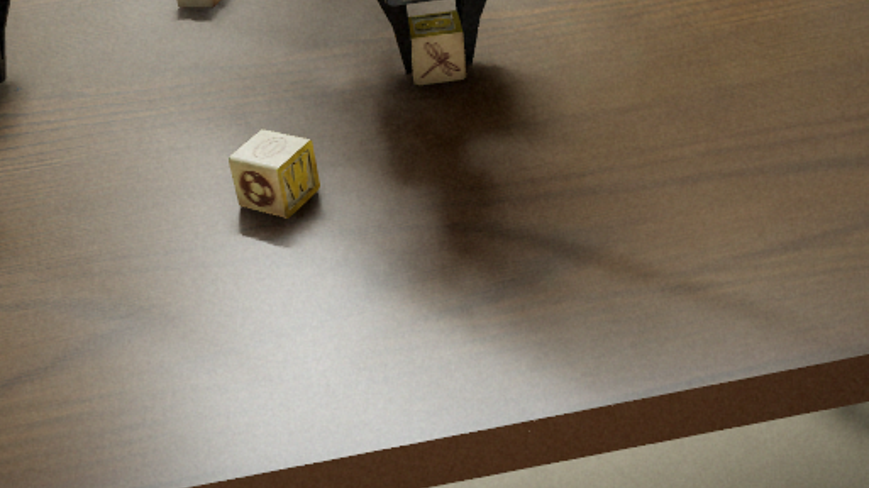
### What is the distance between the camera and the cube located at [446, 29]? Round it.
The image puts the cube located at [446, 29] at a depth of 0.60 metres.

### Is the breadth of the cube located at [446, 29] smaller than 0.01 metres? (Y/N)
N

